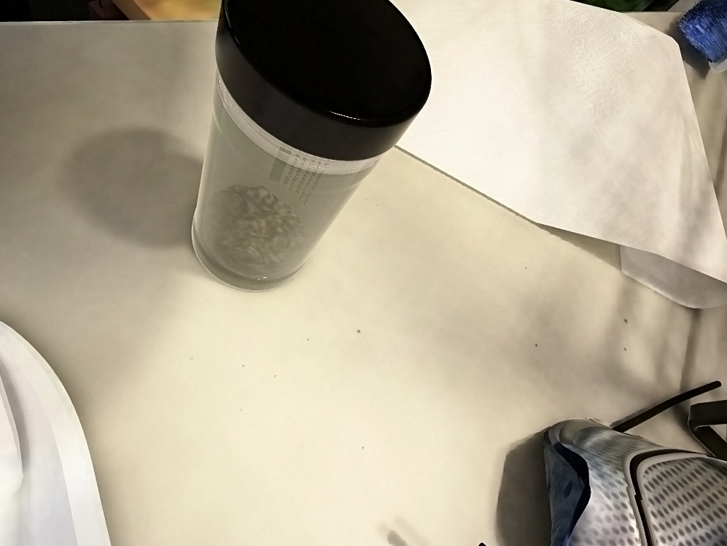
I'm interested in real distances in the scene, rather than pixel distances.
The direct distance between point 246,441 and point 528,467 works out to 5.0 inches.
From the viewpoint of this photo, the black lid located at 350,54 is 3.7 inches away.
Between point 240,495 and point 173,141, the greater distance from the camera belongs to point 173,141.
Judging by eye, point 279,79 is 3.2 inches from the camera.
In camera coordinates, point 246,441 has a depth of 5.9 inches.
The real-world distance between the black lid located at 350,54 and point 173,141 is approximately 4.7 inches.
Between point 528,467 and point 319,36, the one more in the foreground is point 319,36.
